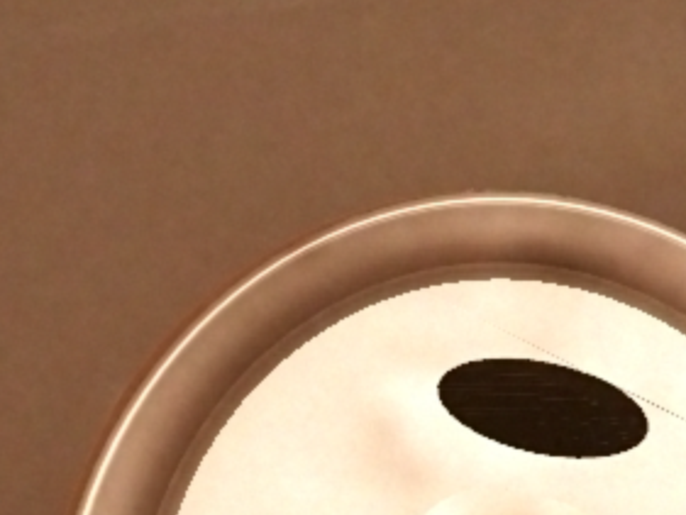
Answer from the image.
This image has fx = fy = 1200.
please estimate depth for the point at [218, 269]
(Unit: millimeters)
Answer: 210
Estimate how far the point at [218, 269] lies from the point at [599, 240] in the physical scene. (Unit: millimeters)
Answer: 135
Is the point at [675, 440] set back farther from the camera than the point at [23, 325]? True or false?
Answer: false
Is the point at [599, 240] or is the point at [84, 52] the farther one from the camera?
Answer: point at [84, 52]
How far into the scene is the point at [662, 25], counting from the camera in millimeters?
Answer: 215
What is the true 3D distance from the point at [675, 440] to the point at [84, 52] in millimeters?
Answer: 171
